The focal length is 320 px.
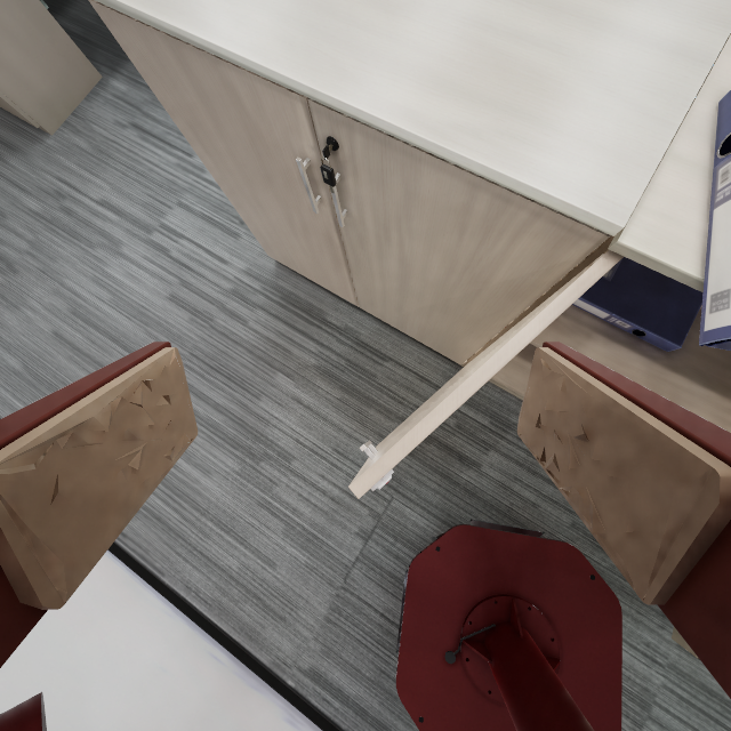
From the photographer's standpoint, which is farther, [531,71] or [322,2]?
[322,2]

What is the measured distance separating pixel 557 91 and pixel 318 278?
0.91m

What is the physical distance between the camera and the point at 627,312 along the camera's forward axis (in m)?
0.72

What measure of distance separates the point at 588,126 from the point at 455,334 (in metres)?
0.58

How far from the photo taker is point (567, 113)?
402mm

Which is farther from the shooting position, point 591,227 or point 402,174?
point 402,174

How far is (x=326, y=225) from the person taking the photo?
2.574 ft

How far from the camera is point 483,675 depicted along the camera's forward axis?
0.83m

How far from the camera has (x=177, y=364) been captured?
6.7 cm

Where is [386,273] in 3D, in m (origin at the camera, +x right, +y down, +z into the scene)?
(0.055, -0.239, 0.836)

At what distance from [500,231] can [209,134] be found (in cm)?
66.5

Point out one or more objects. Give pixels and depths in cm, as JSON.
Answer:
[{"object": "cabinet door", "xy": [507, 347], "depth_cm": 37.9}]

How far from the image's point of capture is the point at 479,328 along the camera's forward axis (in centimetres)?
81.8

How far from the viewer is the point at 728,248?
33.5cm

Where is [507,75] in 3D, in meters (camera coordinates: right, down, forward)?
(0.186, -0.378, 0.419)

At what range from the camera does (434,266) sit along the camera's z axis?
2.205 ft

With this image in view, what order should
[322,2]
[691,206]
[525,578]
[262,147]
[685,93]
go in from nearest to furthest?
[691,206]
[685,93]
[322,2]
[262,147]
[525,578]

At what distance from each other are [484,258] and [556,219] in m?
0.15
